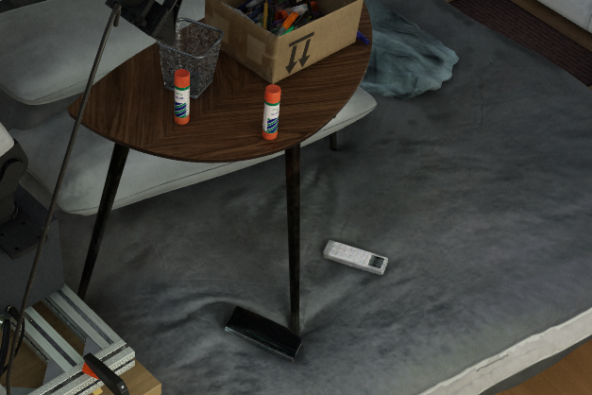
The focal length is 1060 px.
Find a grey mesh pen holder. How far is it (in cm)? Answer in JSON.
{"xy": [198, 81], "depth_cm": 199.6}
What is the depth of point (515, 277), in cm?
237.2
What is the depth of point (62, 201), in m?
2.242
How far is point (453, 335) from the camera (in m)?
2.231
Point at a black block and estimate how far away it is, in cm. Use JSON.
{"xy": [270, 335], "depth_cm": 214.5}
